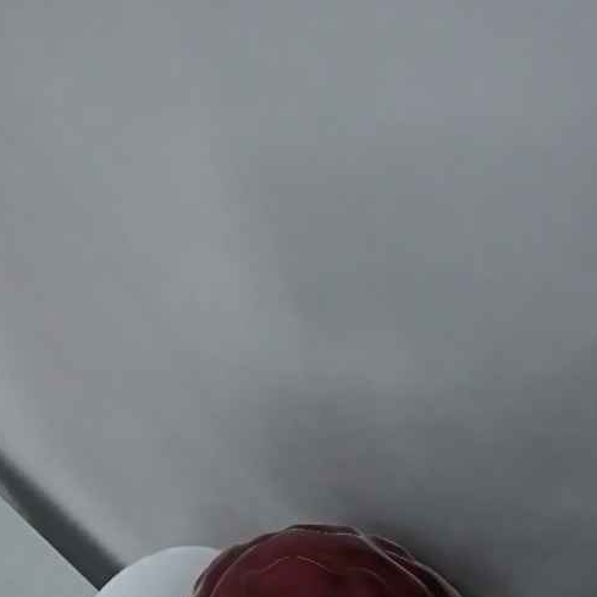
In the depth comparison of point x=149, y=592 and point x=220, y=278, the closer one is point x=220, y=278.
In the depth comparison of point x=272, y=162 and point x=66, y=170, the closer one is point x=272, y=162.
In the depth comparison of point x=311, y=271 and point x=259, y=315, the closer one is point x=311, y=271.
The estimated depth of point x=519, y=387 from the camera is 9 centimetres.
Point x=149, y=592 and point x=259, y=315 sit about 10 centimetres from each other.
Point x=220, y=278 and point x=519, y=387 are 7 centimetres apart.
